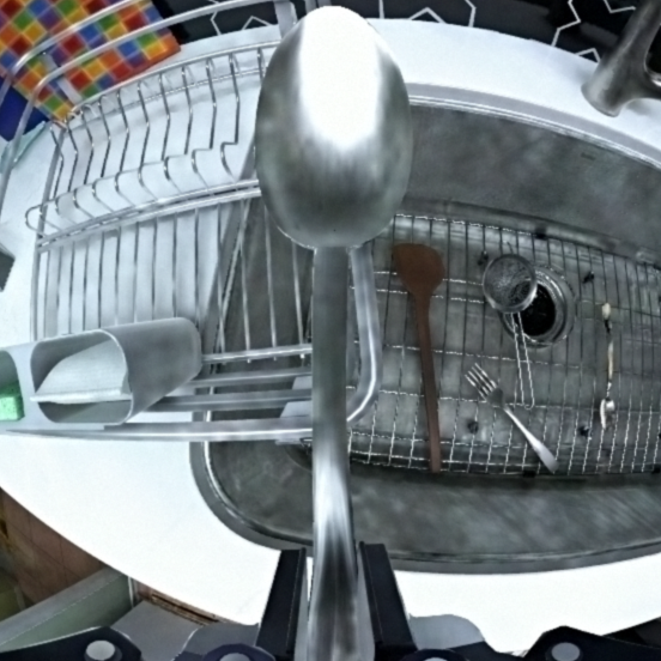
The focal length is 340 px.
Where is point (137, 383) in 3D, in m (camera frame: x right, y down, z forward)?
(-0.089, 0.024, 0.137)

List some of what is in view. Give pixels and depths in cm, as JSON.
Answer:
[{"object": "grey utensil holder", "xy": [169, 353], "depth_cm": 17.9}, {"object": "brown wooden spoon", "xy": [422, 282], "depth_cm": 44.1}, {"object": "metal dish rack", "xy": [285, 18], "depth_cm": 23.4}, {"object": "sink bottom grid", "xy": [590, 278], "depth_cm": 41.1}, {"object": "faucet", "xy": [602, 94], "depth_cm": 21.1}, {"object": "metal utensil", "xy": [338, 141], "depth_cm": 9.9}]

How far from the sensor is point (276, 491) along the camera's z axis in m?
0.31

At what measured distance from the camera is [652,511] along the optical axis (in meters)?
0.24

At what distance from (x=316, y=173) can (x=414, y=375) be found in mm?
389

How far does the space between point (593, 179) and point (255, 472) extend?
1.712 feet

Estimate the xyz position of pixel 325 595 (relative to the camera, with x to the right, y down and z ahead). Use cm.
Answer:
(-0.1, 6.7, 6.7)

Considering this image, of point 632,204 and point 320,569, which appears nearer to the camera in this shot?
point 320,569

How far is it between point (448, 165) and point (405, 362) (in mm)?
266

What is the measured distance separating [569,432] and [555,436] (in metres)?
0.03

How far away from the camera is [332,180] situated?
0.10 meters

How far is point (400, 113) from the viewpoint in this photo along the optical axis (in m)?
0.09

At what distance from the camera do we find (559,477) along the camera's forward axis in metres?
0.38

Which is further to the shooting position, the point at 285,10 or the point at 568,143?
the point at 568,143

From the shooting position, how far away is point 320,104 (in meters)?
0.10

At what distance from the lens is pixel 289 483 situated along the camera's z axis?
0.34 m

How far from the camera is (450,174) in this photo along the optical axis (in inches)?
15.15

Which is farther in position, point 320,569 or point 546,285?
point 546,285
